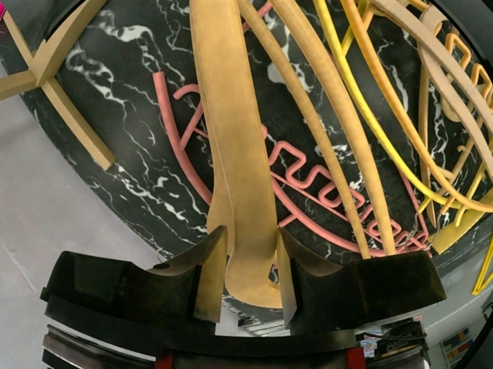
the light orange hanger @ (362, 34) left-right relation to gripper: Right.
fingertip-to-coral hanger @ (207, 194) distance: 79 mm.
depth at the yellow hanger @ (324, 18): 112 mm.
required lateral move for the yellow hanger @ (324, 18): Right.
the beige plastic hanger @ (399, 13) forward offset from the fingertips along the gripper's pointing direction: 56 mm.
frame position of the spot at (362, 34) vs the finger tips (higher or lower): Higher.
